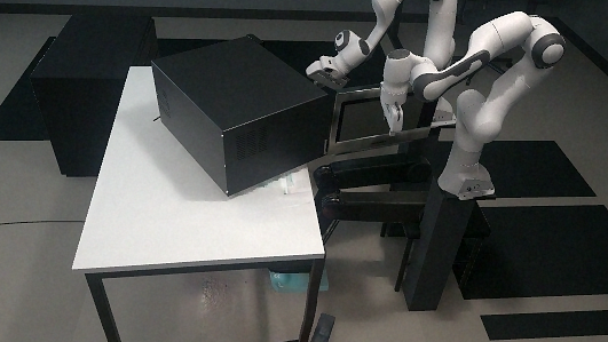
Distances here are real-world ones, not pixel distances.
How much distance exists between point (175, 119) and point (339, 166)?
31.80 inches

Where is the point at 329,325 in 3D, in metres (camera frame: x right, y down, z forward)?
(0.117, 0.719, 2.357)

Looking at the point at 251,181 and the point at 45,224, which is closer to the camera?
the point at 251,181

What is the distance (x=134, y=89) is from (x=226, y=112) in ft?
3.005

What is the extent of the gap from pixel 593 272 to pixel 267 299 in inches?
69.70

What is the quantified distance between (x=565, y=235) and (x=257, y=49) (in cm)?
208.8

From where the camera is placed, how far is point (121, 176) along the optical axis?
2.006m

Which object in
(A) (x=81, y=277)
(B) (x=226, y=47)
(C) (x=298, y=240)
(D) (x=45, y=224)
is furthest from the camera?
(D) (x=45, y=224)

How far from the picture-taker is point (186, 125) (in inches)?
79.00

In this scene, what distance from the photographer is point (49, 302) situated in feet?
7.962

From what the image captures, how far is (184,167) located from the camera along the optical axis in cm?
206.9

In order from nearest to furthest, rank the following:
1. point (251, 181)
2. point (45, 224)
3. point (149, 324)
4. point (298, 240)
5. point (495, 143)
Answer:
point (298, 240) → point (251, 181) → point (149, 324) → point (45, 224) → point (495, 143)

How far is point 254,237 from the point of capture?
1789mm

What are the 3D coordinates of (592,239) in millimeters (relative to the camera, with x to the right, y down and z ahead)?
(1679, 400, 2928)

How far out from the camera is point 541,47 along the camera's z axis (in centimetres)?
158.4

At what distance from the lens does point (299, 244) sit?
1.774 meters

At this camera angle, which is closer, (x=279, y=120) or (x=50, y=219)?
(x=279, y=120)

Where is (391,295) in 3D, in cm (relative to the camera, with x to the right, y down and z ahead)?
(43.9, 63.0, 255.2)

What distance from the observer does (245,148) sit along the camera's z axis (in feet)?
5.999

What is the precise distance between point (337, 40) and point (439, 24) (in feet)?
1.404

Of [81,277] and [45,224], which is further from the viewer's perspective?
[45,224]

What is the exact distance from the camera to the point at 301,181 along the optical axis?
6.689ft

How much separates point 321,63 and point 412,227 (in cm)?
84.3
